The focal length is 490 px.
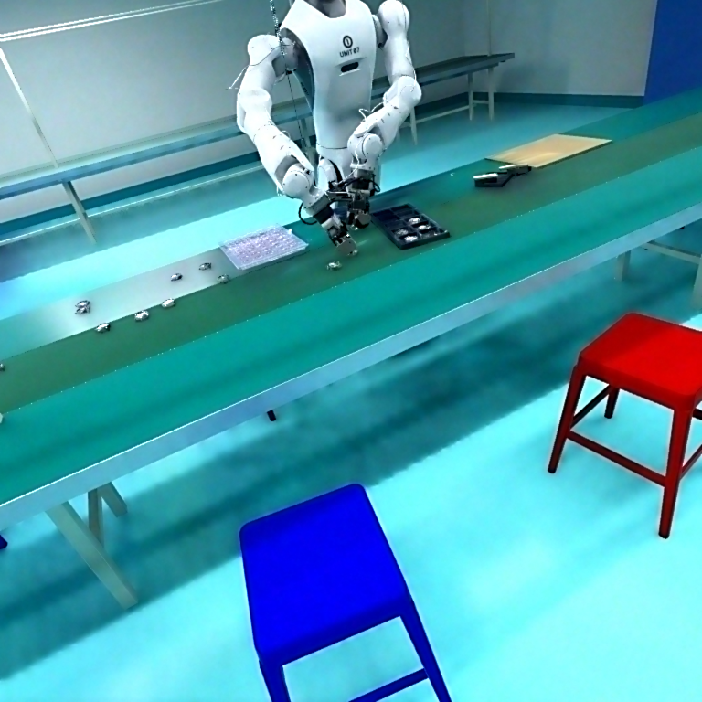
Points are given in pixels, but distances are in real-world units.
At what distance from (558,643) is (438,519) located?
44.0 centimetres

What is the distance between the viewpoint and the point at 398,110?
1645 millimetres

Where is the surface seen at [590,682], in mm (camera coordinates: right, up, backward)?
(527, -728, -1074)

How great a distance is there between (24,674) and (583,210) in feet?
6.679

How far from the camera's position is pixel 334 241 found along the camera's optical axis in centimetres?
144.1

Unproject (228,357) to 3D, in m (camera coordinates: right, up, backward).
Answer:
(-0.279, -0.016, -1.120)

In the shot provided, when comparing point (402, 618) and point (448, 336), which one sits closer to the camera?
point (402, 618)

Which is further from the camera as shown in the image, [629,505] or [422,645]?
[629,505]

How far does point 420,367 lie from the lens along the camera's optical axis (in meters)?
2.125

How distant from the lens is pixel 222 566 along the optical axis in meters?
1.482

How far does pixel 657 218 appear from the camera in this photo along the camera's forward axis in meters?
1.319

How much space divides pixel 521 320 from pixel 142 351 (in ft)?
5.592

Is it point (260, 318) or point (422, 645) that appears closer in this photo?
point (422, 645)

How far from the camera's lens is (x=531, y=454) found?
162.3 centimetres

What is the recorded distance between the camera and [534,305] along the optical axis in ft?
7.787

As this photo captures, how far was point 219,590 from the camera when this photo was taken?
1.416 meters

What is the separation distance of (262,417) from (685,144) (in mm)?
1909

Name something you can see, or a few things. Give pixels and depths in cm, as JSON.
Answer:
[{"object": "black tray", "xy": [388, 227], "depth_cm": 162.1}, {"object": "stool", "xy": [650, 362], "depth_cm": 122.7}]
